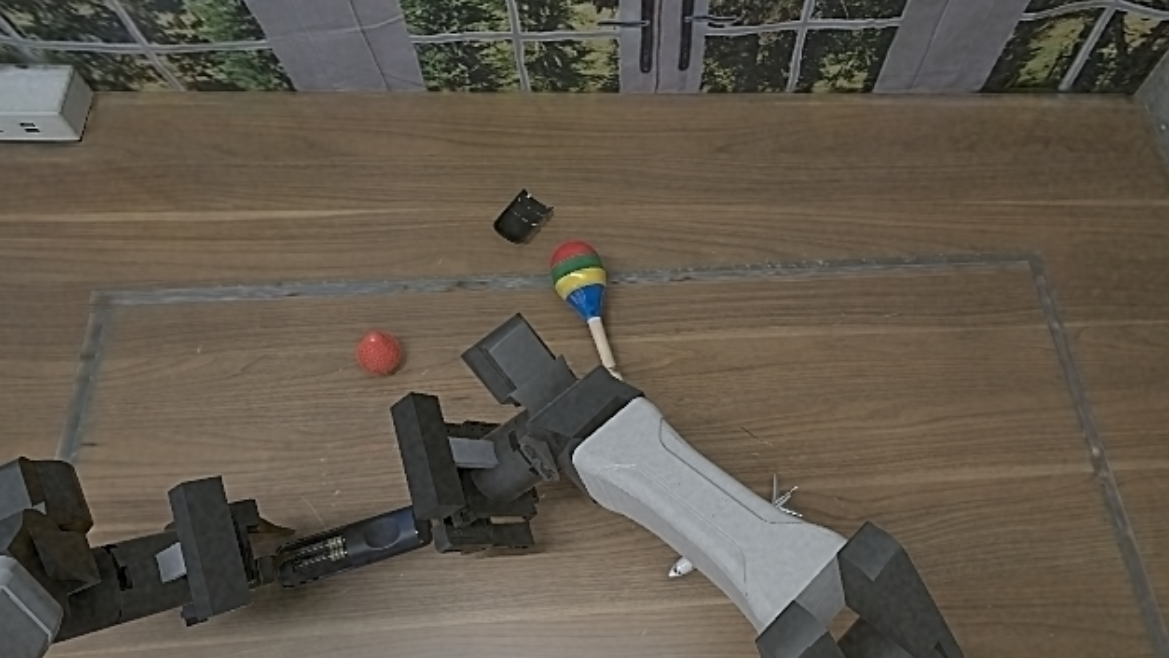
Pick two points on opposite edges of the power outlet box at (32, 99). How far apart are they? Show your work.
Real span ≈ 8.5 cm
Edge pixels: (32, 63), (32, 141)
Apparent span = 141 − 63 = 78 px
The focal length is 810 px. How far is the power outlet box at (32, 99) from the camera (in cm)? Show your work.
Depth = focal length × real span / apparent span = 810 × 8.5 / 78 = 88.3 cm
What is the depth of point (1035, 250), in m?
0.992
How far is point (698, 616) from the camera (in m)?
0.770
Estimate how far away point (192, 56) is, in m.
0.906
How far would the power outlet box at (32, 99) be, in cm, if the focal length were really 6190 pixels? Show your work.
Depth = focal length × real span / apparent span = 6190 × 8.5 / 78 = 674.6 cm
